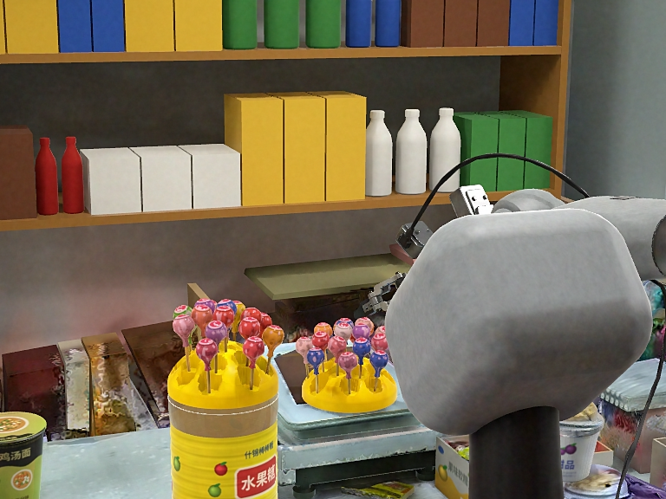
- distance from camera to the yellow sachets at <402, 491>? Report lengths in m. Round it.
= 1.6
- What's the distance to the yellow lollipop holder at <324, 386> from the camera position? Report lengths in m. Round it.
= 1.7
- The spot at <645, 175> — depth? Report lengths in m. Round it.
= 2.7
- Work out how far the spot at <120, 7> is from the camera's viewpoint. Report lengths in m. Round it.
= 2.3
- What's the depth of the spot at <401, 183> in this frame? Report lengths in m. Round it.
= 2.6
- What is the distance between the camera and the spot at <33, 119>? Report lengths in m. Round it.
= 2.6
